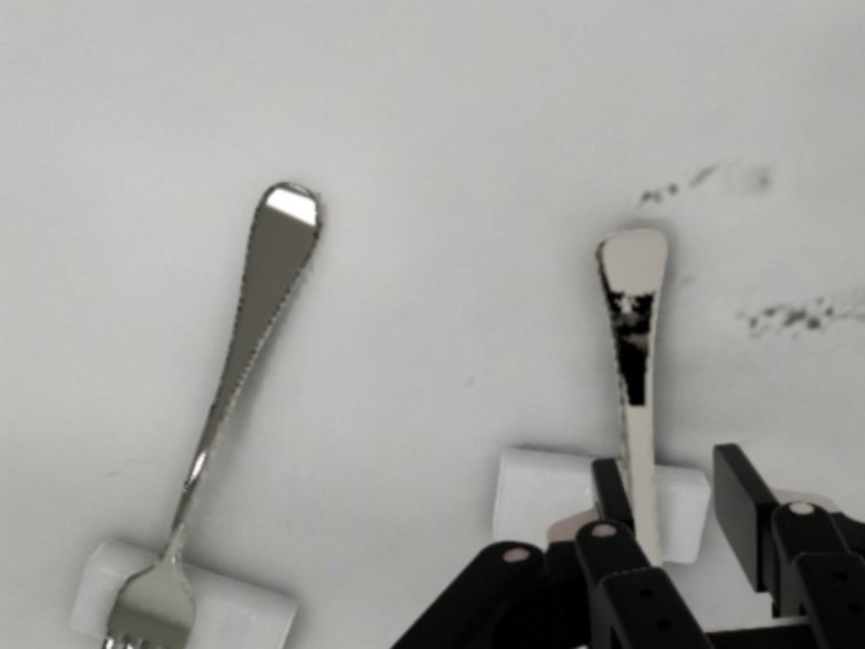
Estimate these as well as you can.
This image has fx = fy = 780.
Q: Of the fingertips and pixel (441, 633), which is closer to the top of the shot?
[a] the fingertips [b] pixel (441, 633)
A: a
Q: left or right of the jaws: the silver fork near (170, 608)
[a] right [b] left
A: b
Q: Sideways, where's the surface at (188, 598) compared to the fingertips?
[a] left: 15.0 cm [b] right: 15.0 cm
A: a
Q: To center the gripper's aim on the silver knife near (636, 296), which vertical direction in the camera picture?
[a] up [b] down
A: a
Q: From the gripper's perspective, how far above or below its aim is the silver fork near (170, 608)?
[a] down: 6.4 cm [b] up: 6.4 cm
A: a
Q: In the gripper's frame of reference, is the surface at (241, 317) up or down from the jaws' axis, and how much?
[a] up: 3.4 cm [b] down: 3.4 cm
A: a
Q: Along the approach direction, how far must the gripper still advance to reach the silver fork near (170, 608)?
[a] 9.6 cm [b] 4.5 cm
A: b
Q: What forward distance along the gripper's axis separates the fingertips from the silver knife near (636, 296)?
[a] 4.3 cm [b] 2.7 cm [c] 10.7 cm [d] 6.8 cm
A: a
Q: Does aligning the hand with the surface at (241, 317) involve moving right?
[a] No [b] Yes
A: a
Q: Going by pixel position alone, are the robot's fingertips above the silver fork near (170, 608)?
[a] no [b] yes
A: b
